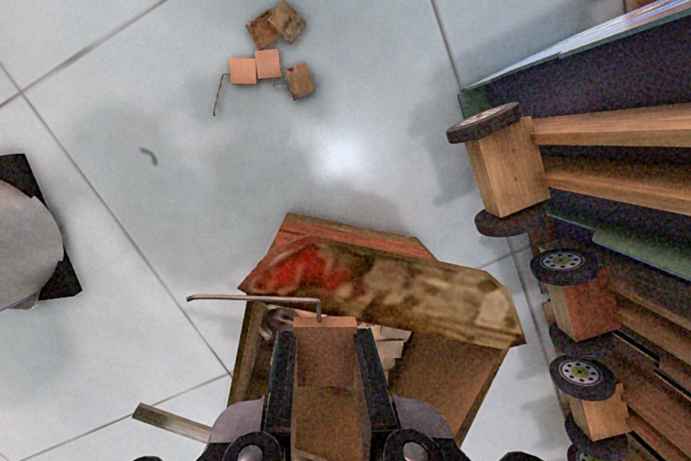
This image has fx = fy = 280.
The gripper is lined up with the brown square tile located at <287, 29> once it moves 28 mm to the left and 172 mm up.
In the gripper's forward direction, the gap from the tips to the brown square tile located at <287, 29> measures 223 mm.
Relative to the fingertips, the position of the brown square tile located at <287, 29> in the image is higher.
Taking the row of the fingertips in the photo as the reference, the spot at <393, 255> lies above it.
